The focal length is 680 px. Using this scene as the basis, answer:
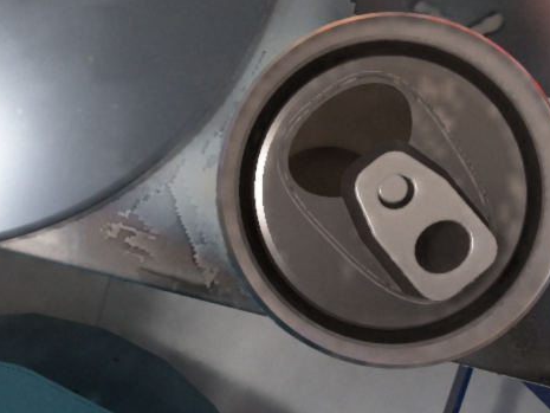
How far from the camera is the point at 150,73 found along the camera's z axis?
229 millimetres

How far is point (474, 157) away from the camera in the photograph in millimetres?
101

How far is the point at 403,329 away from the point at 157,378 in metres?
0.587

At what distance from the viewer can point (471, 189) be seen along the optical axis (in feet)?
0.332

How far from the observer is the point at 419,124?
0.102m

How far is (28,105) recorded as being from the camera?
0.751ft

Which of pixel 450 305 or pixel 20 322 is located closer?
pixel 450 305

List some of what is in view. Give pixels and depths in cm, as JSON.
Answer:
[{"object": "silver can", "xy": [400, 225], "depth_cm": 9.8}]

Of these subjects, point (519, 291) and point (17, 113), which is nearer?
point (519, 291)

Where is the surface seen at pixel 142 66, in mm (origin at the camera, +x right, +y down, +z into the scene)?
(-45, -47, 229)

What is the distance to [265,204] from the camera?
0.331 ft

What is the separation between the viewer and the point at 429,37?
0.331 ft

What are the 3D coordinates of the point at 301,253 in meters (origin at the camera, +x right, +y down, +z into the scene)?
(0.004, 0.007, 0.101)

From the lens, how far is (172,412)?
1.979 ft

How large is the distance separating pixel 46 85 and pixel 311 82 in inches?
6.01

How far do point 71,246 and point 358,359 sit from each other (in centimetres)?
15.8

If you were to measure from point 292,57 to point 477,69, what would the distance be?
2.8cm

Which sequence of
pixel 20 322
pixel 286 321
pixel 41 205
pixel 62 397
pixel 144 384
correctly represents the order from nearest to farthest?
pixel 286 321 → pixel 41 205 → pixel 62 397 → pixel 144 384 → pixel 20 322
